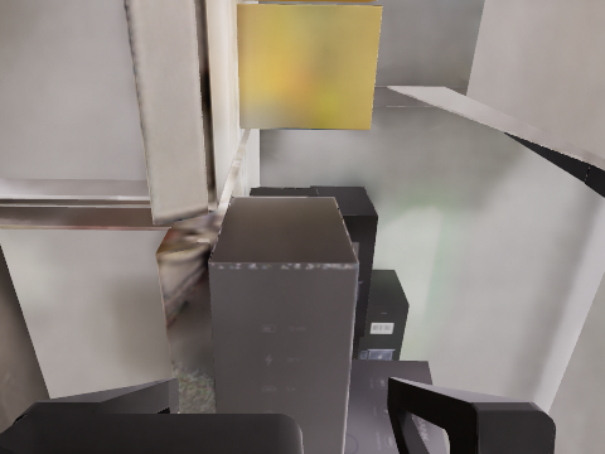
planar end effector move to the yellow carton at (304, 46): right: 2 centimeters; up: 19 centimeters
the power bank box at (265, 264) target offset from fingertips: left: 1 centimeter; up: 5 centimeters; forward: 2 centimeters
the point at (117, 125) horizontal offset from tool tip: left: 10 centimeters
